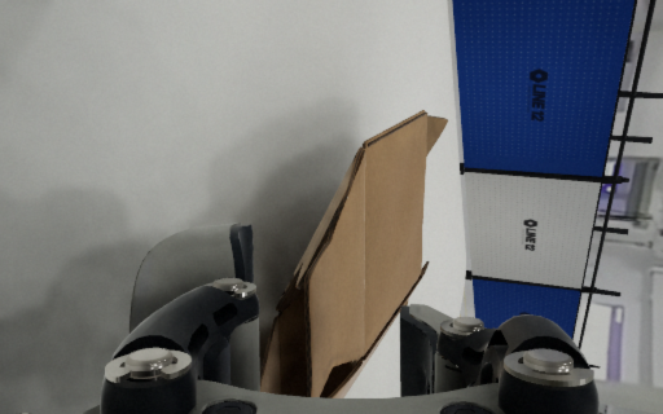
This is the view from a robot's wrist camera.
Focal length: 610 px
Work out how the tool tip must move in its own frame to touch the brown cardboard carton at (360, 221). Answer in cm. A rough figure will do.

right: 1 centimetre, up: 2 centimetres, forward: 5 centimetres

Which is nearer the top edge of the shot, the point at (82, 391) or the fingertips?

the fingertips

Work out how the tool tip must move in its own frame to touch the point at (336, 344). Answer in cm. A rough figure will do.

right: 0 centimetres, down: 1 centimetre, forward: 3 centimetres

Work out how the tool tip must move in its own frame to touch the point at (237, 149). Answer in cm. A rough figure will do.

left: 3 centimetres, up: 4 centimetres, forward: 5 centimetres

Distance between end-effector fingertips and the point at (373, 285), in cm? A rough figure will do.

7 centimetres

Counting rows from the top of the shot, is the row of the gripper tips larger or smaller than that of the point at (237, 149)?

larger

